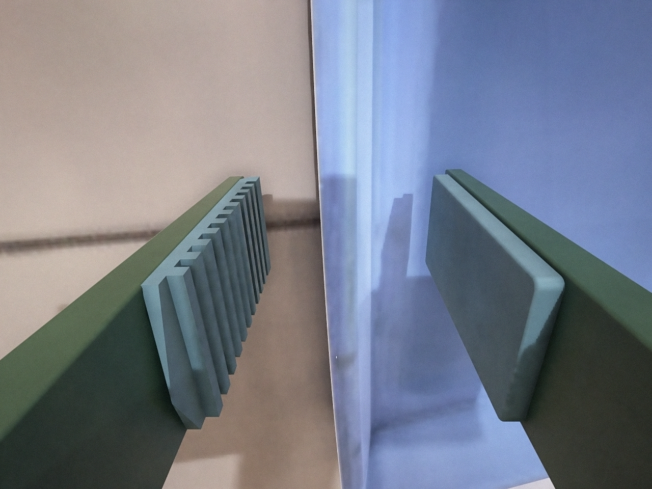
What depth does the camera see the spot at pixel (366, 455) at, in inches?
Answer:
It's 5.5 in away.
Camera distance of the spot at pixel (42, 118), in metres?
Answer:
About 0.088 m from the camera.
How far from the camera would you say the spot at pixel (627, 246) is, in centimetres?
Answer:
The spot at pixel (627, 246) sits about 14.9 cm away.
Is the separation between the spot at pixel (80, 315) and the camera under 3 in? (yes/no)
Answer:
yes
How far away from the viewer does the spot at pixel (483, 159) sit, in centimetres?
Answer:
The spot at pixel (483, 159) sits about 11.7 cm away.
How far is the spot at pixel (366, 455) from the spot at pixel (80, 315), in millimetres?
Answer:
About 136 mm, straight-line.
